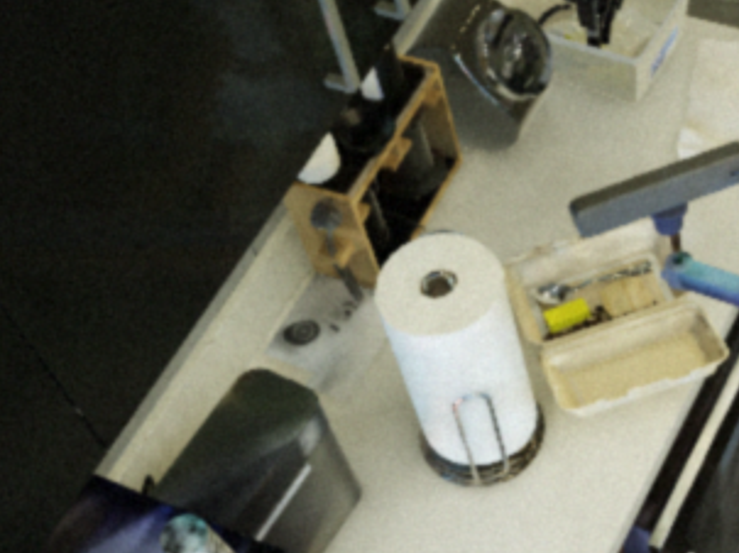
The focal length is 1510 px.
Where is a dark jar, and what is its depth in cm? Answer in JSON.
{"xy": [441, 42], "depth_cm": 208.2}
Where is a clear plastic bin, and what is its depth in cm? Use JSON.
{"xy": [625, 84], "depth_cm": 220.2}
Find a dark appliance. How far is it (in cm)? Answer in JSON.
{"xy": [307, 527], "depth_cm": 187.2}
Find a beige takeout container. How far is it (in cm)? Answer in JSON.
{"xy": [657, 348], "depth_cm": 198.9}
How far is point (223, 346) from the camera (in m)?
2.028
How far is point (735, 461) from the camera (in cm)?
222.6
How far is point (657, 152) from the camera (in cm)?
219.3
